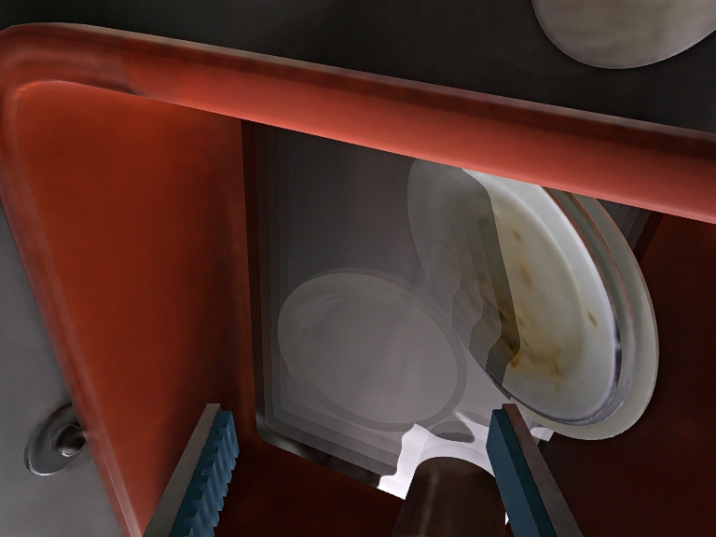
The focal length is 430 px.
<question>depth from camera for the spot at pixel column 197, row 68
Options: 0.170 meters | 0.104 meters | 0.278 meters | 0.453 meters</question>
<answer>0.170 meters</answer>
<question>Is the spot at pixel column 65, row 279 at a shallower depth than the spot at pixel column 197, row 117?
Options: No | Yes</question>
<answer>Yes</answer>
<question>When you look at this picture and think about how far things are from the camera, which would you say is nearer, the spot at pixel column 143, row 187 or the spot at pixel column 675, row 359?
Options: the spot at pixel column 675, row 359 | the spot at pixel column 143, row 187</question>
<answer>the spot at pixel column 675, row 359</answer>
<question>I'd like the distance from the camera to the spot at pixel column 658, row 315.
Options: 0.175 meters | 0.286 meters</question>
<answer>0.286 meters</answer>
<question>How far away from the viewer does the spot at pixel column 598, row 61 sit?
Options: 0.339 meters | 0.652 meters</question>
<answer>0.339 meters</answer>
